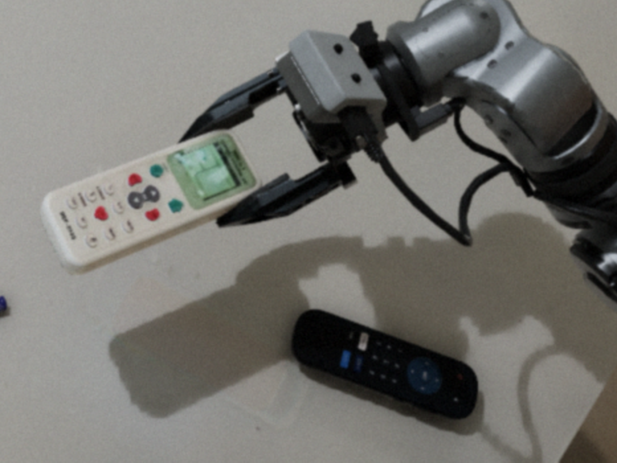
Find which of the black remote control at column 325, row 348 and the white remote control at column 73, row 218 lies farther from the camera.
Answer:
the black remote control
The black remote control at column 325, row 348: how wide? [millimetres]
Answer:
43 mm
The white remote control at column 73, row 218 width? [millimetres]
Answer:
51 mm
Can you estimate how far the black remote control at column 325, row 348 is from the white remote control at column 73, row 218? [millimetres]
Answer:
235 mm
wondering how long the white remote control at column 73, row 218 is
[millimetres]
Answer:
133 mm
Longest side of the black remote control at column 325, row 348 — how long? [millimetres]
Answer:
141 mm
